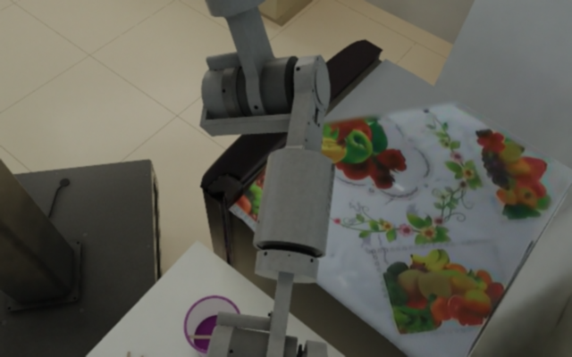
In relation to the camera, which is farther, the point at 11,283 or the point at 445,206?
the point at 11,283

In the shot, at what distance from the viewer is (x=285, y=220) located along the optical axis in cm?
41.9

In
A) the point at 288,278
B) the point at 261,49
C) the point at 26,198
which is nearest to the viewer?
the point at 288,278

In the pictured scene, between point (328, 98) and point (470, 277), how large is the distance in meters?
0.490

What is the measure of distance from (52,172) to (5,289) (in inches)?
16.73

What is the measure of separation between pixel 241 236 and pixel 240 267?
0.189 meters

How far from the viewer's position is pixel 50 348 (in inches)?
44.48

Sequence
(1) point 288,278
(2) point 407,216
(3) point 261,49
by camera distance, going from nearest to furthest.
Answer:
(1) point 288,278 < (3) point 261,49 < (2) point 407,216

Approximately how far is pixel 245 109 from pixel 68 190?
1.052 meters

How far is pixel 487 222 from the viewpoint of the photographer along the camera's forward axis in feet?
2.885

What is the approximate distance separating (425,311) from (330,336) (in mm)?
258

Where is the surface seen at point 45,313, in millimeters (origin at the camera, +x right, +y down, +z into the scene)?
(-620, 349, 1174)

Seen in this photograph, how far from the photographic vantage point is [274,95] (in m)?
0.494

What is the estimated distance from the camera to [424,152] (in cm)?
95.7

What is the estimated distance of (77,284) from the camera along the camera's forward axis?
3.964 ft

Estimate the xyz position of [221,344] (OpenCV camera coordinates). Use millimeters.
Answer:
(-55, 142, 388)

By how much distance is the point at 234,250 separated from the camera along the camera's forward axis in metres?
1.010

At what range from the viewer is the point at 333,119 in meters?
0.987

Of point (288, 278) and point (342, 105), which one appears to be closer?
point (288, 278)

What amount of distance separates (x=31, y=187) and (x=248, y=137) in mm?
823

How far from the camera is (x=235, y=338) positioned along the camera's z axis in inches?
15.52

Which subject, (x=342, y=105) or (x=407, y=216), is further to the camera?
(x=342, y=105)

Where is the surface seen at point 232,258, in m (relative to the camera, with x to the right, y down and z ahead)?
(-0.124, 0.187, 1.067)
